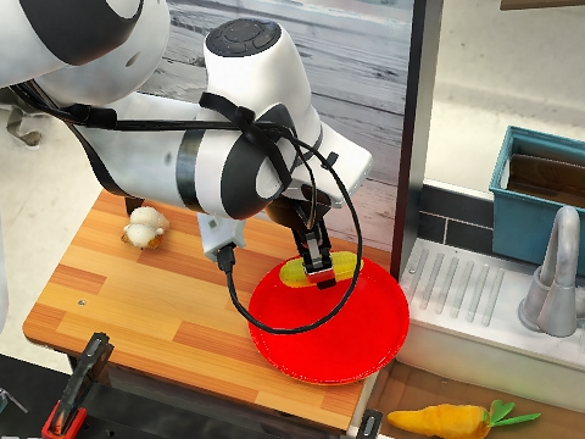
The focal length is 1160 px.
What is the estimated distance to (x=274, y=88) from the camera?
1.018 meters

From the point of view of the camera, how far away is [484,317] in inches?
52.12

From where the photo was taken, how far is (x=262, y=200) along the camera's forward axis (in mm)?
1010

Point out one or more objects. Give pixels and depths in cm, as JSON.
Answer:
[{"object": "white plush toy", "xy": [140, 234], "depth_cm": 136.7}, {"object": "grey tap", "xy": [553, 310], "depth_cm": 113.9}, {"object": "carrot plushie", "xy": [480, 424], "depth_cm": 130.4}]

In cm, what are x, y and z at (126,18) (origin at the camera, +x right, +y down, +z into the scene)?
(-9.3, -11.2, 64.3)

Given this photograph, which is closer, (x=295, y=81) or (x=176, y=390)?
(x=295, y=81)

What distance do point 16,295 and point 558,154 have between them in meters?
1.139

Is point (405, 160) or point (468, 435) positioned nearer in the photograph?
point (405, 160)

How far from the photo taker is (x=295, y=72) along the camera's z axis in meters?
1.036

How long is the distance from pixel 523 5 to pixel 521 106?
30.6cm

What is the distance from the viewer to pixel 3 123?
235.9 cm

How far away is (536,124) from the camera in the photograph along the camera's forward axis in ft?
7.561

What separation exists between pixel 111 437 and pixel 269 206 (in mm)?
278

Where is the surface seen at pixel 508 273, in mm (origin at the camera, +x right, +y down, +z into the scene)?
(254, 64, 1362)

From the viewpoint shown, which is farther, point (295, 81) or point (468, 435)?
point (468, 435)

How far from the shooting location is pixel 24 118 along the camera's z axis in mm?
2366

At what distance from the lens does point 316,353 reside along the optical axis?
1293mm

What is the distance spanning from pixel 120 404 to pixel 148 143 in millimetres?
246
